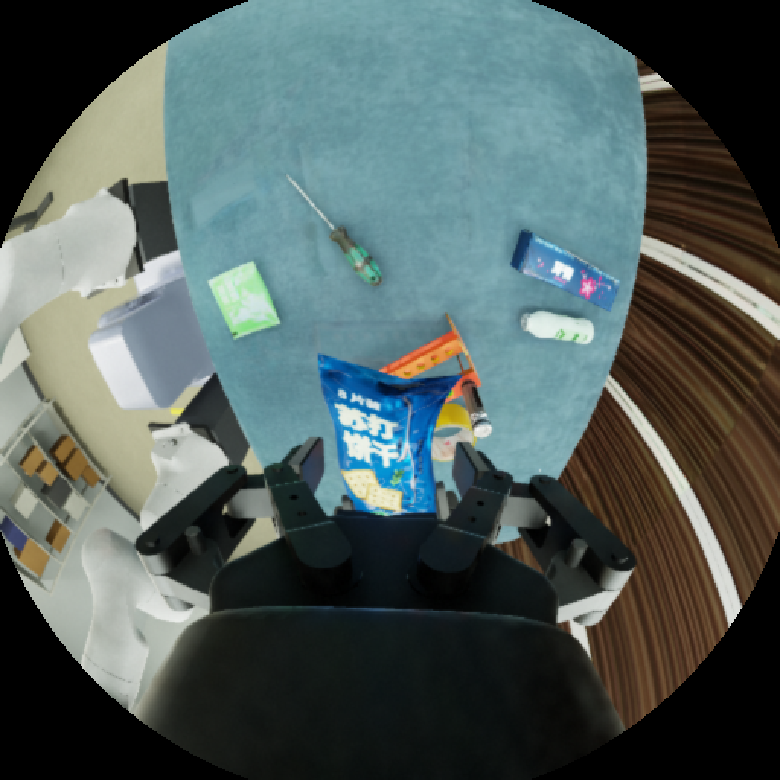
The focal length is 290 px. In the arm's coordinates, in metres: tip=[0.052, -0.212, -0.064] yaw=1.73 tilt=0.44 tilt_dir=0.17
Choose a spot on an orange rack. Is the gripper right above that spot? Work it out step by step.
Orange rack: pixel (441, 352)
Where the gripper would land: (389, 437)
Offset right in the image: about 0.058 m
Offset up in the image: about -0.046 m (as if seen from straight overhead; perspective puts the point's pixel above the landing spot)
Image right, in the arm's axes = (cos(yaw), sin(yaw)) = (cos(1.73), sin(1.73)) = (-0.159, 0.987)
Image up, in the arm's axes = (-sin(yaw), cos(yaw)) = (-0.987, -0.159)
Move = offset right * image right + offset up * image up = 0.058 * (-0.159, 0.987) + (-0.046) * (-0.987, -0.159) = (0.036, 0.065) m
Goal = tip + move = (0.052, -0.212) + (0.036, 0.065) = (0.088, -0.147) m
Length of the move = sqrt(0.036^2 + 0.065^2) = 0.074 m
Lined up (within 0.02 m)? 0.074 >= 0.02, so no
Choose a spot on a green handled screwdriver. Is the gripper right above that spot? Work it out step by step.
Green handled screwdriver: pixel (363, 261)
Where the gripper would land: (389, 437)
Offset right in the image: about -0.038 m
Offset up in the image: about 0.055 m
Image right, in the arm's axes = (cos(yaw), sin(yaw)) = (cos(1.73), sin(1.73)) = (-0.159, 0.987)
Image up, in the arm's axes = (-sin(yaw), cos(yaw)) = (-0.987, -0.159)
Move = offset right * image right + offset up * image up = -0.038 * (-0.159, 0.987) + 0.055 * (-0.987, -0.159) = (-0.048, -0.046) m
Goal = tip + move = (0.052, -0.212) + (-0.048, -0.046) = (0.004, -0.258) m
Length of the move = sqrt((-0.048)^2 + (-0.046)^2) = 0.066 m
Lined up (within 0.02 m)? 0.066 >= 0.02, so no
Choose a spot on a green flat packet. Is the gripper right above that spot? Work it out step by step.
Green flat packet: pixel (239, 285)
Where the gripper would land: (389, 437)
Offset right in the image: about -0.213 m
Offset up in the image: about 0.028 m
Image right, in the arm's axes = (cos(yaw), sin(yaw)) = (cos(1.73), sin(1.73)) = (-0.159, 0.987)
Image up, in the arm's axes = (-sin(yaw), cos(yaw)) = (-0.987, -0.159)
Move = offset right * image right + offset up * image up = -0.213 * (-0.159, 0.987) + 0.028 * (-0.987, -0.159) = (0.006, -0.215) m
Goal = tip + move = (0.052, -0.212) + (0.006, -0.215) = (0.058, -0.427) m
Length of the move = sqrt(0.006^2 + (-0.215)^2) = 0.215 m
Lined up (within 0.02 m)? 0.215 >= 0.02, so no
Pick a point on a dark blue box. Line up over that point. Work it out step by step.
Dark blue box: pixel (546, 258)
Where the gripper would land: (389, 437)
Offset right in the image: about 0.181 m
Offset up in the image: about 0.083 m
Image right, in the arm's axes = (cos(yaw), sin(yaw)) = (cos(1.73), sin(1.73)) = (-0.159, 0.987)
Image up, in the arm's axes = (-sin(yaw), cos(yaw)) = (-0.987, -0.159)
Move = offset right * image right + offset up * image up = 0.181 * (-0.159, 0.987) + 0.083 * (-0.987, -0.159) = (-0.111, 0.165) m
Goal = tip + move = (0.052, -0.212) + (-0.111, 0.165) = (-0.059, -0.047) m
Length of the move = sqrt((-0.111)^2 + 0.165^2) = 0.199 m
Lined up before the move (within 0.02 m)? 0.199 >= 0.02, so no
